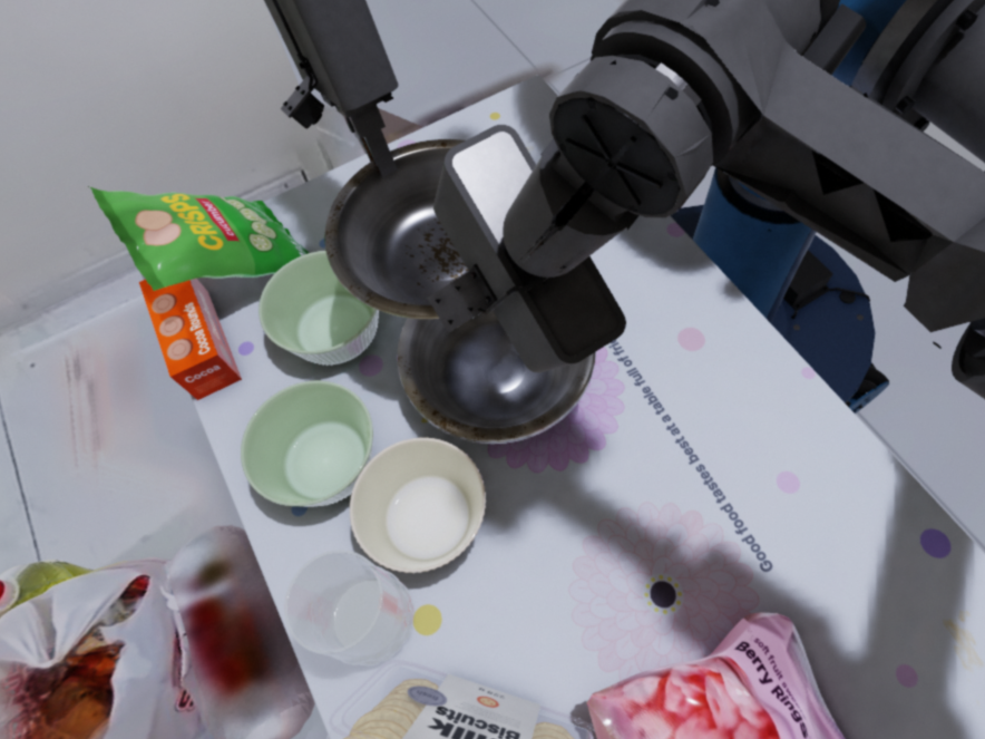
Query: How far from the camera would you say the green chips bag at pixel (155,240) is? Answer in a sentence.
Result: The green chips bag at pixel (155,240) sits about 24.3 inches away.
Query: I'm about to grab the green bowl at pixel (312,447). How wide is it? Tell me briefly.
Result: About 4.7 inches across.
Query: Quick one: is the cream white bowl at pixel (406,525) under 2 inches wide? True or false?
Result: False.
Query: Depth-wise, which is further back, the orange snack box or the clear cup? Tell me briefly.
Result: The orange snack box.
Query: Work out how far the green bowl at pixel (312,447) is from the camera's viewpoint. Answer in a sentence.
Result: It's roughly 25.1 inches from the lens.
